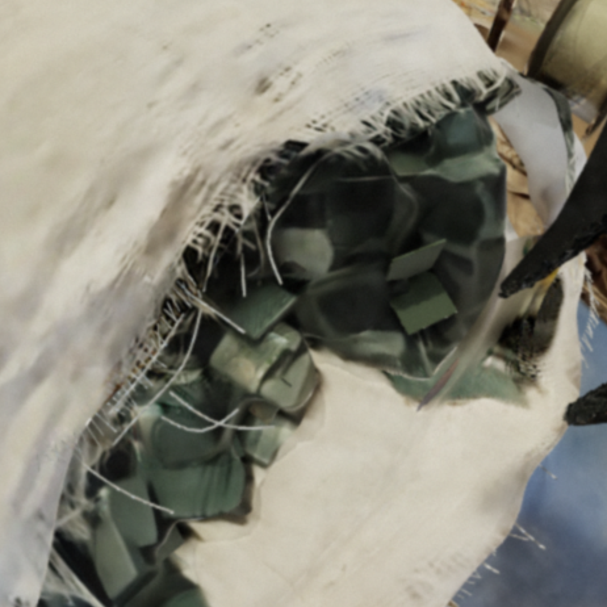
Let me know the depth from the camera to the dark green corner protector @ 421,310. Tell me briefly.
30.6 cm from the camera.
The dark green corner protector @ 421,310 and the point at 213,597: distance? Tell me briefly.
I'd say 27.7 cm.
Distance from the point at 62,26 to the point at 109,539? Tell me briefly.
I'd say 35.8 cm.
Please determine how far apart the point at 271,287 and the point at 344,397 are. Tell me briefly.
It's about 10.8 cm.
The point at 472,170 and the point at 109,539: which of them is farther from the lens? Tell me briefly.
The point at 472,170 is deeper.
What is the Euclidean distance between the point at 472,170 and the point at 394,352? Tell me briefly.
Around 15.7 cm, point to point.
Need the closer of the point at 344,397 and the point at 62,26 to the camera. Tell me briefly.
I'd say the point at 62,26.
